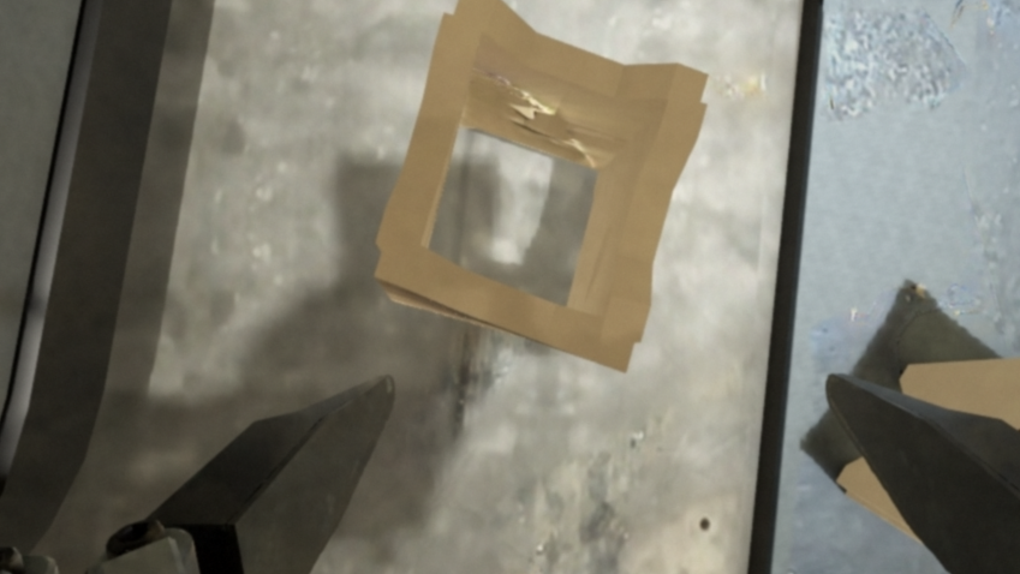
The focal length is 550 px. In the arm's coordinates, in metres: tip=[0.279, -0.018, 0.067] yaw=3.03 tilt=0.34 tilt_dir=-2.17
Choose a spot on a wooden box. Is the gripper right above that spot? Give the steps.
Wooden box: at (554, 94)
Going straight down, the gripper lands at: (596, 361)
Offset right in the image ≈ -0.007 m
Offset up in the image ≈ 0.088 m
Image right, in the arm's axes = (cos(yaw), sin(yaw)) = (cos(3.03), sin(3.03)) = (-0.994, 0.111)
Image up, in the arm's axes = (-sin(yaw), cos(yaw)) = (-0.111, -0.994)
Move = offset right * image right + offset up * image up = -0.007 * (-0.994, 0.111) + 0.088 * (-0.111, -0.994) = (-0.003, -0.088) m
Target = tip + move = (0.279, -0.018) + (-0.003, -0.088) = (0.276, -0.106) m
Length of the move = sqrt((-0.003)^2 + (-0.088)^2) = 0.088 m
Lined up (within 0.02 m)? 0.088 >= 0.02, so no
